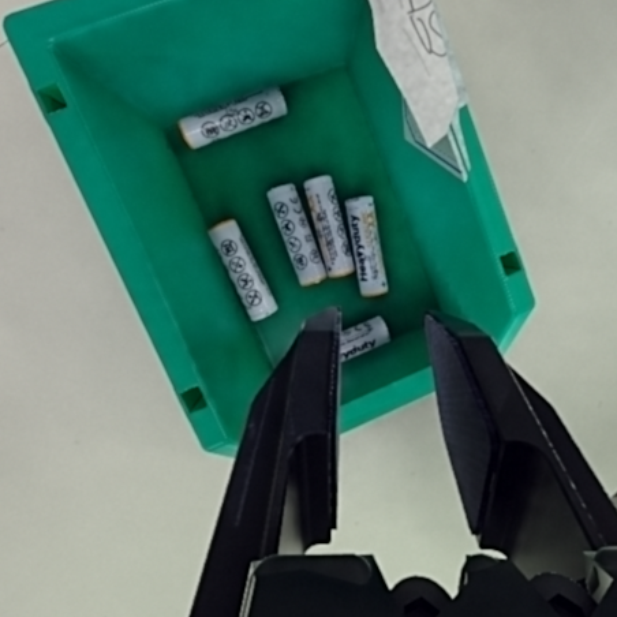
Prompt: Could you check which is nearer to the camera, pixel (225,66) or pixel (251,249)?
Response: Pixel (225,66).

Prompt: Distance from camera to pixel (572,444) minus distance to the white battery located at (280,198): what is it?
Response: -11.1 centimeters.

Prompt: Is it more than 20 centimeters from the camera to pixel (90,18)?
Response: Nope.

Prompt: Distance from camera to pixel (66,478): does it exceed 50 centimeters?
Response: Nope.

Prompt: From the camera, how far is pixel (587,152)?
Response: 18.0 centimeters.

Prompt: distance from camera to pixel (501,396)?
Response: 5.9 centimeters.

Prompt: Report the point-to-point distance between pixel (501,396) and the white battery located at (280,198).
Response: 13.7 centimeters.

